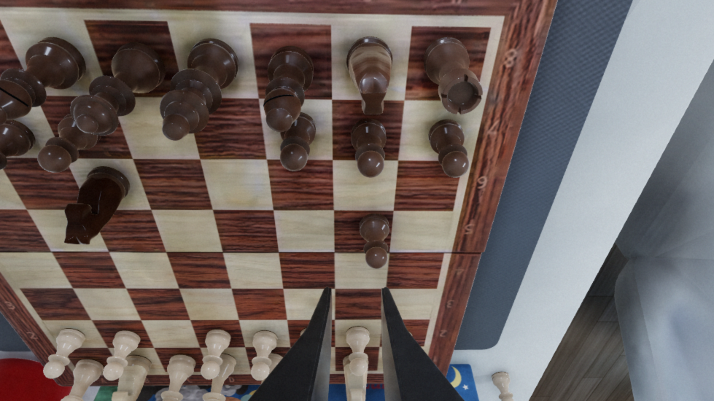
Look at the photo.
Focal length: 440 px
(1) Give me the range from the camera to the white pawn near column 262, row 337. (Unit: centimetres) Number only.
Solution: 28.0
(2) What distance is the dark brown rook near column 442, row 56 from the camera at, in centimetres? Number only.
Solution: 16.2
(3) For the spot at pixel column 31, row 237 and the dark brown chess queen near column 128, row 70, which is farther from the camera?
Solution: spot at pixel column 31, row 237
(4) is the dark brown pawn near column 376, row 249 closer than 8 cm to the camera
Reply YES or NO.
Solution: NO
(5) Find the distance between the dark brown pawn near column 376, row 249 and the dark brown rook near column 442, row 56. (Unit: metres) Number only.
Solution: 0.091
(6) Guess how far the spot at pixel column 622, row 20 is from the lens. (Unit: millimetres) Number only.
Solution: 194
